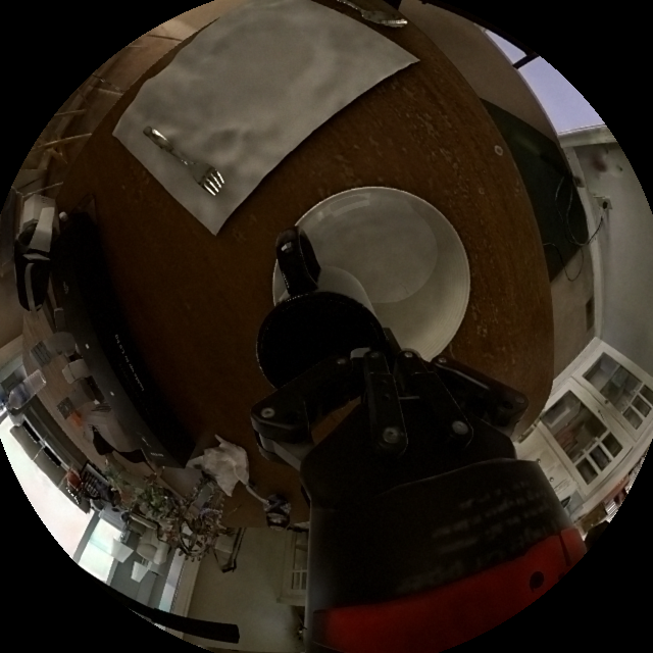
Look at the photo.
Question: Distance from the long black case at <128, 387> to the white cloth at <214, 117>? In inches, please.
Answer: 15.4 inches.

Question: What distance is the long black case at <128, 387> from the camera at? In inches, please.
Answer: 10.5 inches.

Question: Quick one: depth of the silver fork at <199, 176>? In inches, please.
Answer: 8.3 inches.

Question: Quick sanity check: the crumpled paper at <221, 460> more than 9 inches out from the camera?
Answer: Yes.

Question: So how far away from us is the white cloth at <214, 117> in this picture? In inches, please.
Answer: 7.2 inches.

Question: In this image, which is closer: pixel <427, 212> or pixel <199, 432>?
Answer: Pixel <427, 212>.

Question: Need to know the nearer one: pixel <385, 460> or pixel <167, 342>.
Answer: Pixel <385, 460>.

